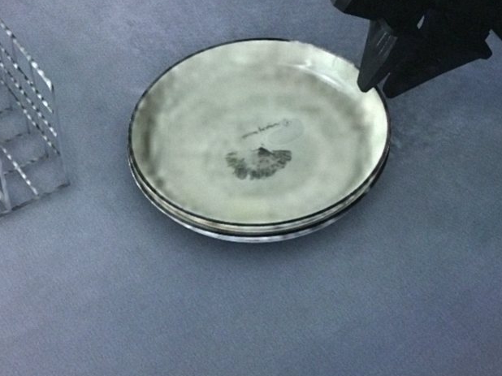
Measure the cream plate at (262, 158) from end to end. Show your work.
Real size ≈ 17.9 cm
Endpoints: (127, 135), (390, 135)
Apparent size = 390 − 127 = 263 px
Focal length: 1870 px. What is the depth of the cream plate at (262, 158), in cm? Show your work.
Depth = focal length × real size ÷ apparent size = 1870 × 17.9 ÷ 263 = 127.3 cm
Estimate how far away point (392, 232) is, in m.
1.256
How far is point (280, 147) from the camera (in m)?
1.290
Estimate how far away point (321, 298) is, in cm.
121.9
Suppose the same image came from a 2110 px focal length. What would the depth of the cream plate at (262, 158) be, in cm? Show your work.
Depth = focal length × real size ÷ apparent size = 2110 × 17.9 ÷ 263 = 143.6 cm
